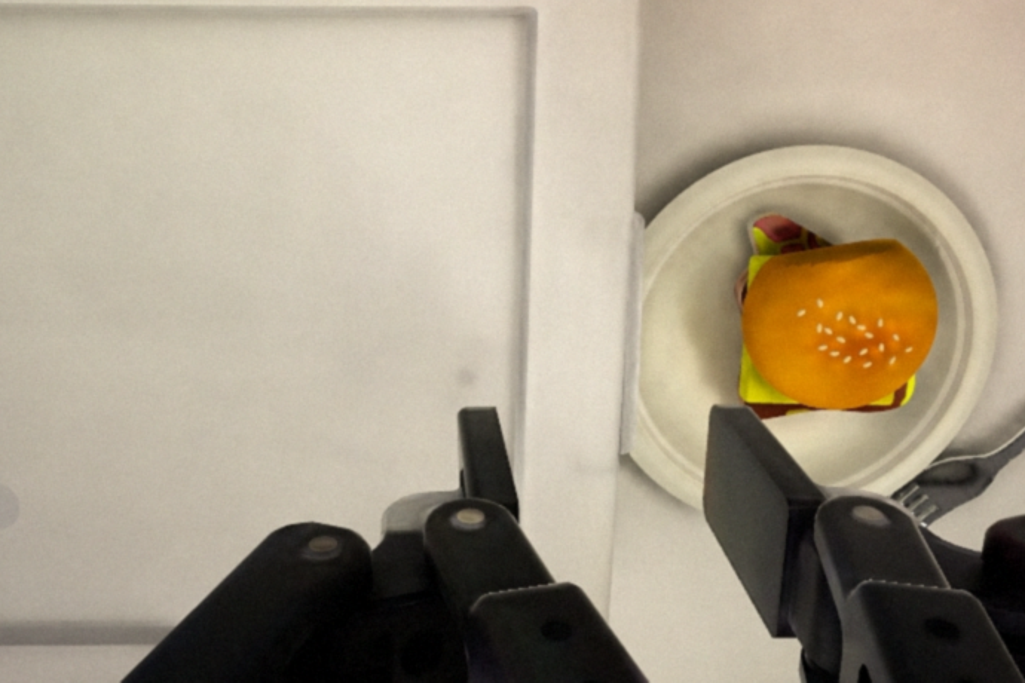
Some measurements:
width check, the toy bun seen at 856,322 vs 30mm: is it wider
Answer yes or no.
yes
